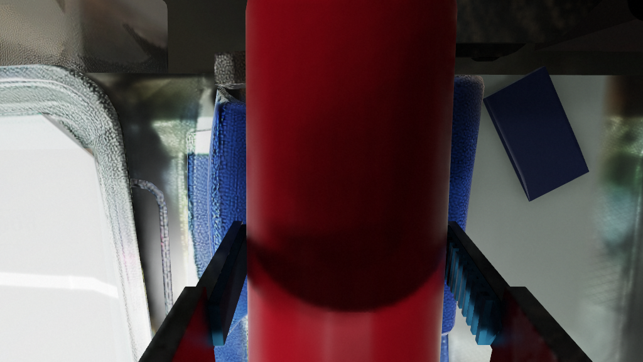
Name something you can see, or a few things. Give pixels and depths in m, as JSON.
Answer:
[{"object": "dark blue block", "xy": [544, 168], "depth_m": 0.208}]

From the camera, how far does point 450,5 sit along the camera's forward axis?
11.4 cm

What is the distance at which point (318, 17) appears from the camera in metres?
0.103

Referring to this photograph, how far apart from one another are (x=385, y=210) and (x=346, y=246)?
0.016 meters

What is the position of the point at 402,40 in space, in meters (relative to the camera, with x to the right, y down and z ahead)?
(0.022, -0.039, 0.105)

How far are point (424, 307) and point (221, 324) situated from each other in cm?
6.4

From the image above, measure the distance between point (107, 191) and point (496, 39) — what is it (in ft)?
1.922

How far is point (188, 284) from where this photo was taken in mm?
222

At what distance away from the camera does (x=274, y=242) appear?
0.394 feet

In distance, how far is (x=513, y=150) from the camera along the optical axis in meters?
0.206

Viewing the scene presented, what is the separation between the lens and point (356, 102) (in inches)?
4.13

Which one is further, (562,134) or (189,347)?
(562,134)

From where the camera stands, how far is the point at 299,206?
11.3 cm

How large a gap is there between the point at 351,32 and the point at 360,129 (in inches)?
1.01

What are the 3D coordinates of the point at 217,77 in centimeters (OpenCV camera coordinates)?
(-4.7, -4.7, 17.2)

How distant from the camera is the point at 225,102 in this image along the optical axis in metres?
0.163

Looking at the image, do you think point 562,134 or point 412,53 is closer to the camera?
point 412,53

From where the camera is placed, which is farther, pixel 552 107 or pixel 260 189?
pixel 552 107
